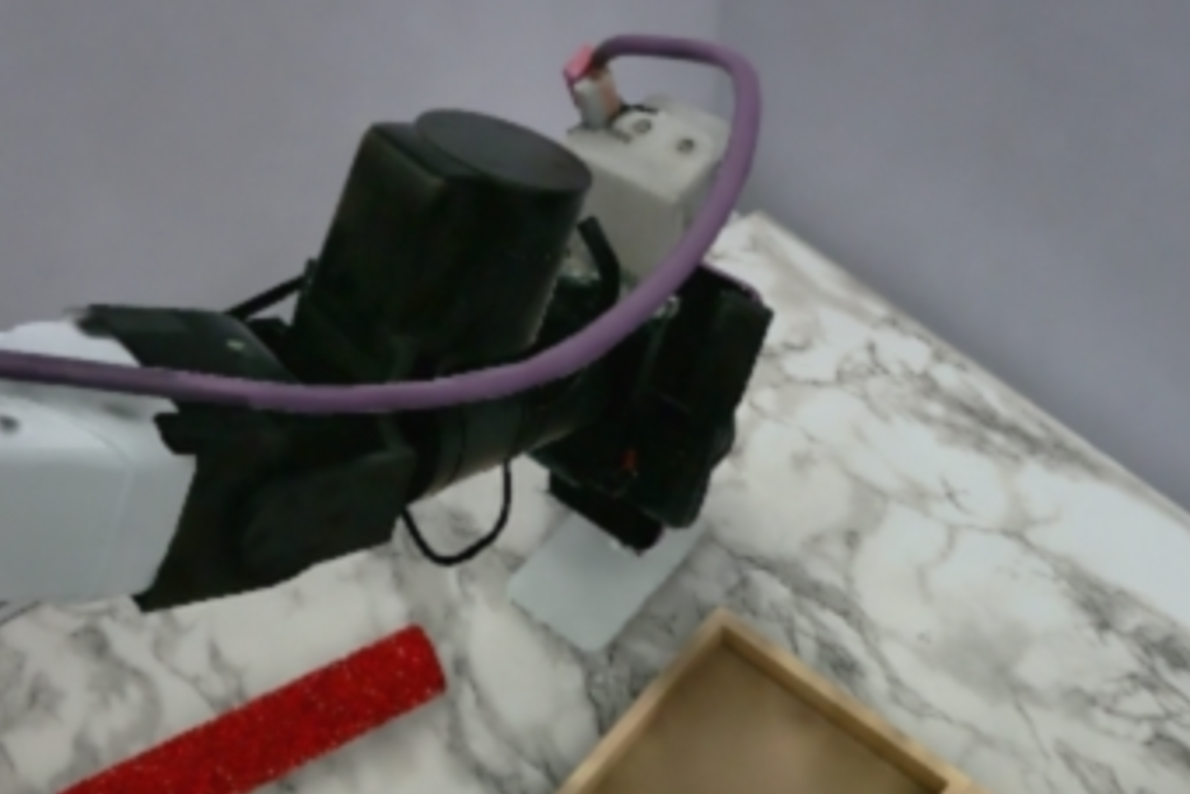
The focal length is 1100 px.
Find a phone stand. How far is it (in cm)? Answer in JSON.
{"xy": [600, 582], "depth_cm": 60.7}
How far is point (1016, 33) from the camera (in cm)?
57.9
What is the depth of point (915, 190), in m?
0.695
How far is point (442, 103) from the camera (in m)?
0.653
